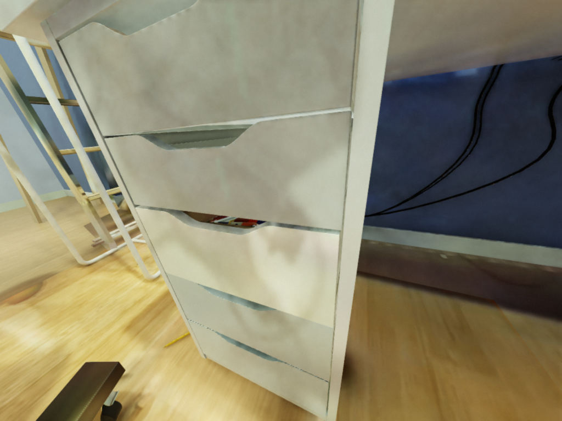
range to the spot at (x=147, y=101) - 7.5 inches
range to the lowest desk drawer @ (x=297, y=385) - 13.3 inches
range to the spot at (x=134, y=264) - 34.9 inches
